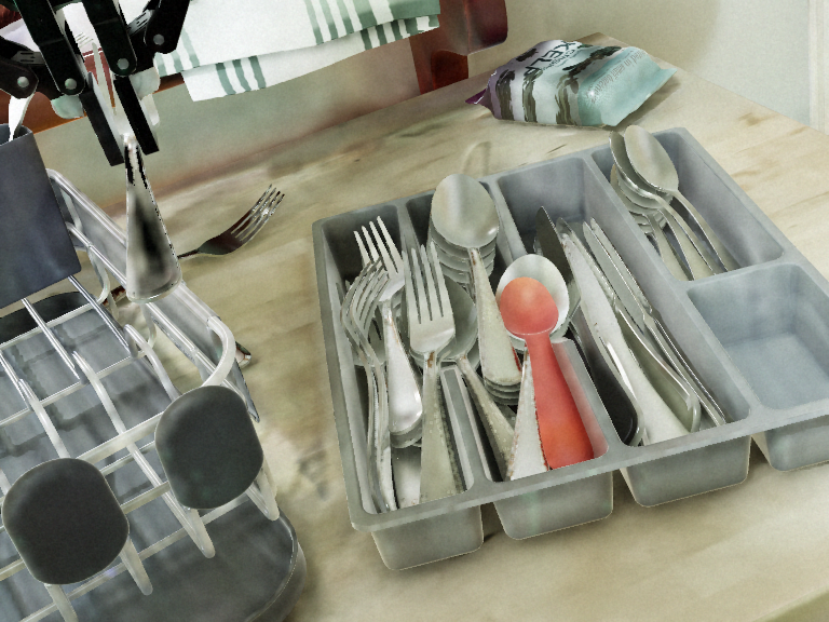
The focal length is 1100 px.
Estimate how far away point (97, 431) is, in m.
0.627
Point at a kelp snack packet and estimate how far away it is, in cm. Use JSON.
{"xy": [537, 82], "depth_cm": 87.4}
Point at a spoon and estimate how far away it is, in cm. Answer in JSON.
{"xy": [655, 171], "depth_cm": 70.6}
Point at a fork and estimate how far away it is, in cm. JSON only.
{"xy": [430, 335], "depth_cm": 62.7}
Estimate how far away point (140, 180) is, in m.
0.470
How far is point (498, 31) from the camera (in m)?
0.891
